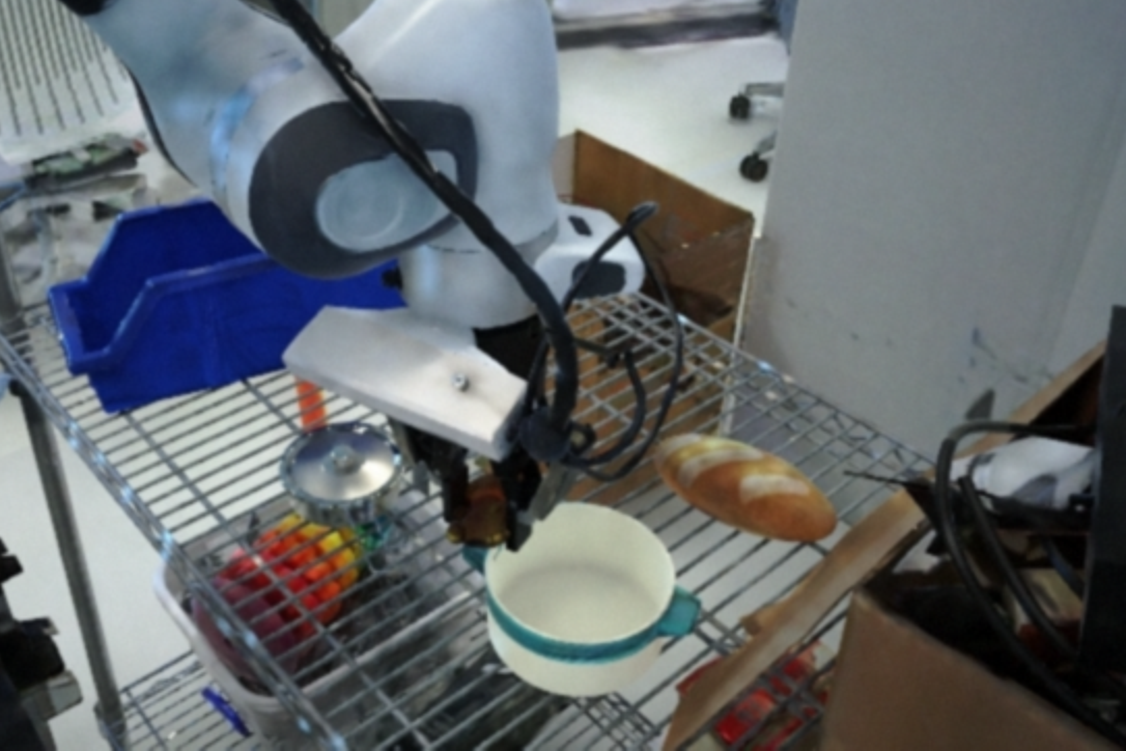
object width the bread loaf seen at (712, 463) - 6.1 cm.
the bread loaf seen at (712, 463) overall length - 14.1 cm.
